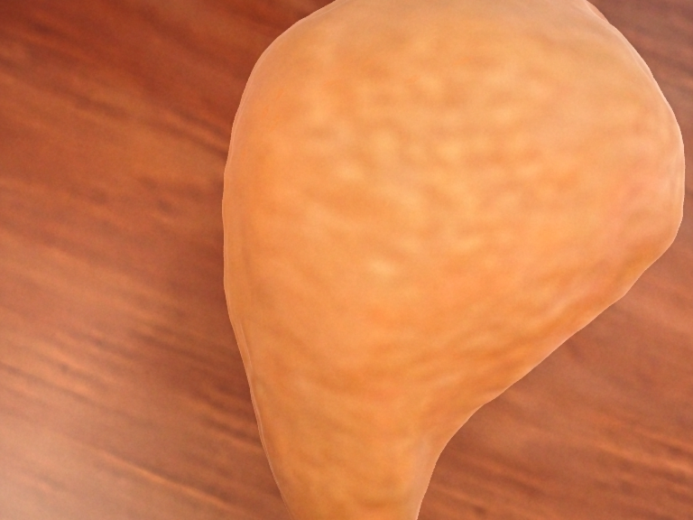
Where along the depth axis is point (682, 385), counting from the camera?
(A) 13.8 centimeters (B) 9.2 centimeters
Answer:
A
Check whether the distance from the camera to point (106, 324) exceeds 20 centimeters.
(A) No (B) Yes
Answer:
A
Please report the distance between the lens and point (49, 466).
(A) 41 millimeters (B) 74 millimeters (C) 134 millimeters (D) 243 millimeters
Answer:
C
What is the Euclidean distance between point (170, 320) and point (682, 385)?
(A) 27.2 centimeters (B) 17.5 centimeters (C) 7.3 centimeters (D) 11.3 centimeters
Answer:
D
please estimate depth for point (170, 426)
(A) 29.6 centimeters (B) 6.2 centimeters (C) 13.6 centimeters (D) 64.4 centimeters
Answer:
C
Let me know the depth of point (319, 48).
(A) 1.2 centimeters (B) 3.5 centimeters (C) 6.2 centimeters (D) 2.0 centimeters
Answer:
C
